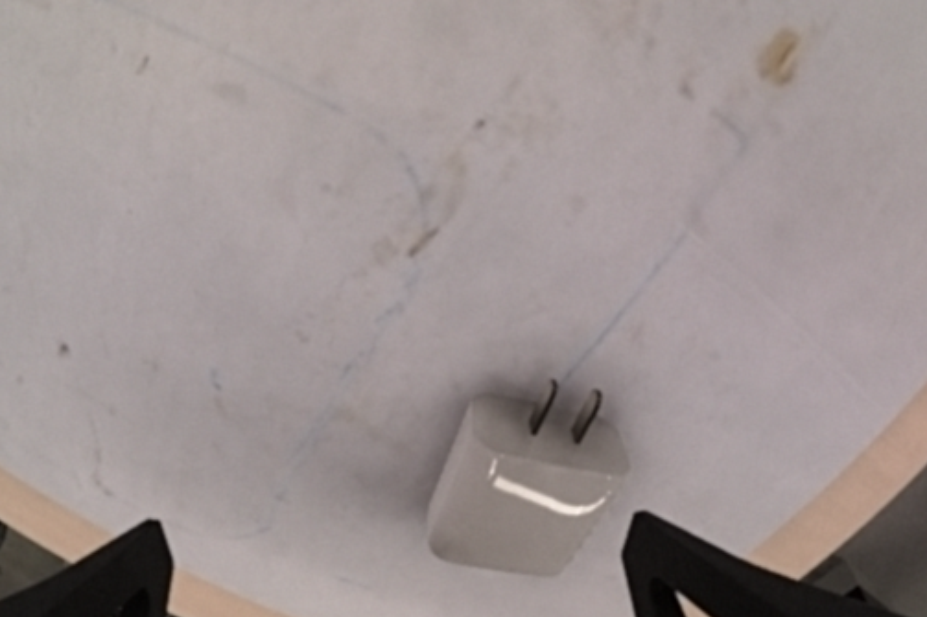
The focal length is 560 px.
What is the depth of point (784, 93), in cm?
11.2
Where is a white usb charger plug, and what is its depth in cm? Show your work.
Location: (481, 512)
Edges: (452, 447), (608, 509)
Apparent size = √((608 − 452)² + (509 − 447)²) = 168 px
Actual size ≈ 4.8 cm
Depth = focal length × actual size / apparent size = 560 × 4.8 / 168 = 16.0 cm
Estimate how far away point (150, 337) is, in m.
0.16
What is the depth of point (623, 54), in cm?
11.3
